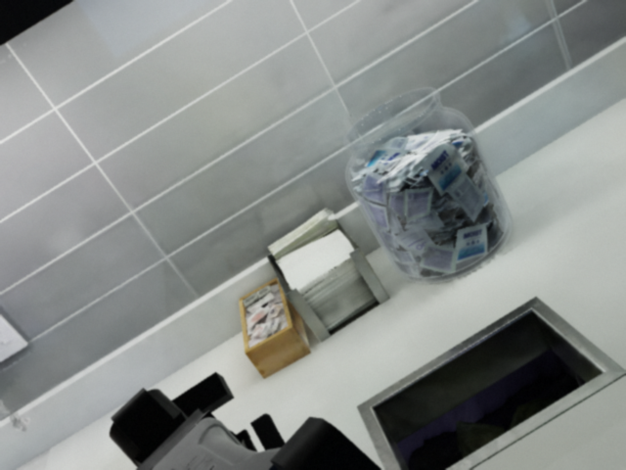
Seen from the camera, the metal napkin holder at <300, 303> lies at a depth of 0.982 m.
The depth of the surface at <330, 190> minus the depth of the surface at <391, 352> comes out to 0.218 m.
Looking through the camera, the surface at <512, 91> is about 1.133 m away.
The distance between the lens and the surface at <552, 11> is 1.092 m.
